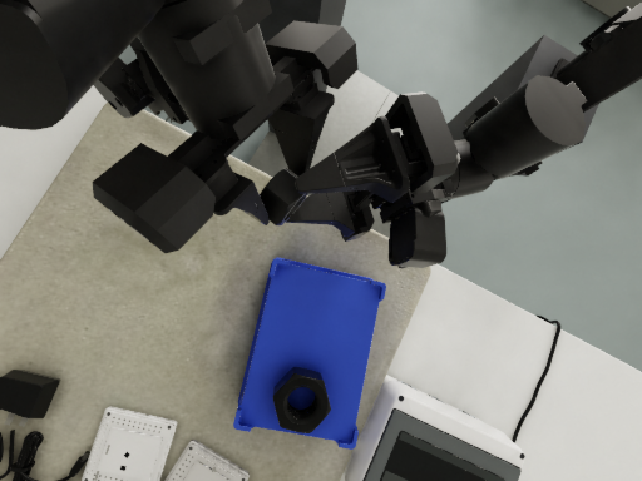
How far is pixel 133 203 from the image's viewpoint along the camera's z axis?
0.480ft

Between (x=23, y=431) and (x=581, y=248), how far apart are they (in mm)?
1743

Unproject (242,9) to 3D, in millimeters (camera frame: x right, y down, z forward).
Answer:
(-35, -104, 137)

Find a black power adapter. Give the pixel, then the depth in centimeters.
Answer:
(31, 396), 33.7 centimeters

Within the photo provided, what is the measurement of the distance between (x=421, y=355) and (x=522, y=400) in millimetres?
184

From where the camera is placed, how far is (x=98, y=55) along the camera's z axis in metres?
0.079

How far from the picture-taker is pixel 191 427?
38.0cm

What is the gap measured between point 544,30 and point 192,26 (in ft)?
6.132

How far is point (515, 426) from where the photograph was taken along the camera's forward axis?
490mm

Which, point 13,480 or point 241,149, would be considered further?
point 241,149

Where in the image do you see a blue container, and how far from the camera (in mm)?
(335, 327), 354 mm

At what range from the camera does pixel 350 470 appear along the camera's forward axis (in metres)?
0.394

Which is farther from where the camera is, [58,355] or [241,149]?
[241,149]

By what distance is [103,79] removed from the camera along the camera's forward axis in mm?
173

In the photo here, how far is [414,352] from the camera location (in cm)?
48.3

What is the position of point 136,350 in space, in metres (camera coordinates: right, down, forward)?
(-0.232, 0.137, 0.382)

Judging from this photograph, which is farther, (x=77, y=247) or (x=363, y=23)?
(x=363, y=23)

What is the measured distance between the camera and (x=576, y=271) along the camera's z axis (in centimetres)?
128.3

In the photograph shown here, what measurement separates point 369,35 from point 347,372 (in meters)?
1.391
